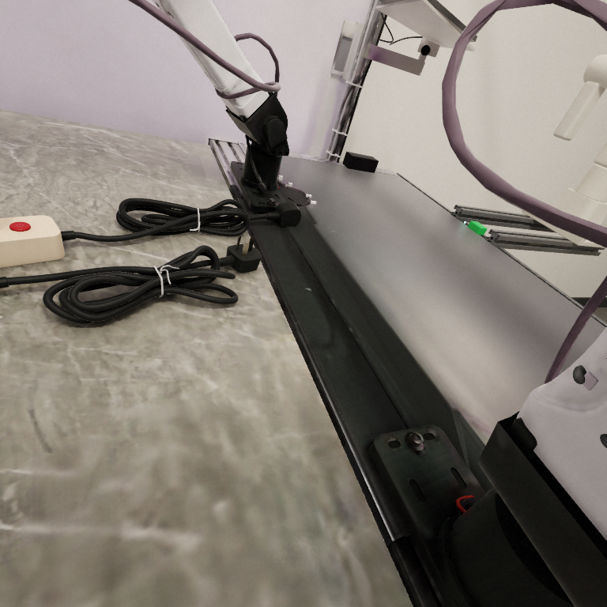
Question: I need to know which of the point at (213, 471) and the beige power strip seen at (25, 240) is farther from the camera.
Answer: The beige power strip seen at (25, 240), by depth.

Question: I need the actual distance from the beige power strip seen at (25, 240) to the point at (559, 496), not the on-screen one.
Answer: About 17.9 in, straight-line.

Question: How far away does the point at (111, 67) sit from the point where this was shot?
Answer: About 28.3 in.

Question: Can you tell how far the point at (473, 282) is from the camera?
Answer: Looks like 23.0 in.

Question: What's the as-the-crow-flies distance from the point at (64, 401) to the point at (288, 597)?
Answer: Straight line: 7.8 in.

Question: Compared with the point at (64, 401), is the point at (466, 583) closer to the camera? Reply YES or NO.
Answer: YES

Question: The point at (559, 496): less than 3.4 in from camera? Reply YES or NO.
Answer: NO

